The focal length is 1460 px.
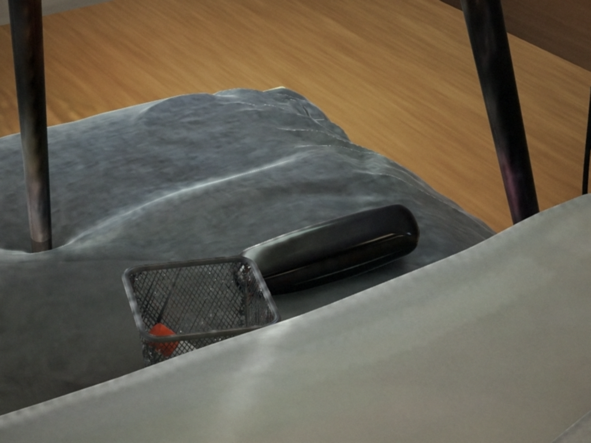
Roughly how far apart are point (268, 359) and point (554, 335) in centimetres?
17.5

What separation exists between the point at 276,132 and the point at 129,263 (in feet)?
0.961

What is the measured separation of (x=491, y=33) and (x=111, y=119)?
1.761ft

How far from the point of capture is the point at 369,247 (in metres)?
1.206

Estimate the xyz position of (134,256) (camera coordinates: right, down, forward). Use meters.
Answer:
(-0.140, 0.031, 1.270)

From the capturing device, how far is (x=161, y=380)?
858 mm

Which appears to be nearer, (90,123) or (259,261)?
(259,261)

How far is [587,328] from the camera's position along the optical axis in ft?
2.938

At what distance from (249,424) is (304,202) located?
53.3 cm

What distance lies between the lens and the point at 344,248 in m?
1.207

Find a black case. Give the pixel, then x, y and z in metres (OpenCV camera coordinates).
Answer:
(392, 229), at (0.081, 0.007, 1.216)

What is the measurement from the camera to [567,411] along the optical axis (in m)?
0.840

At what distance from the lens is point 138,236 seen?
4.286ft

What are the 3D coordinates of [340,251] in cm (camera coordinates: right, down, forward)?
(3.7, 2.5, 120.6)

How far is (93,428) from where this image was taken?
2.670 feet

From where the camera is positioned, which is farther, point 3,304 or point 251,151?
point 251,151

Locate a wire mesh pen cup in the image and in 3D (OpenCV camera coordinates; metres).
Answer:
(136, 315), at (-0.109, 0.064, 0.997)

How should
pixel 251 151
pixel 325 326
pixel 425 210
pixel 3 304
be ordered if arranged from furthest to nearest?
pixel 251 151
pixel 425 210
pixel 3 304
pixel 325 326

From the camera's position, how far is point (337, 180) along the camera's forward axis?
4.498 feet
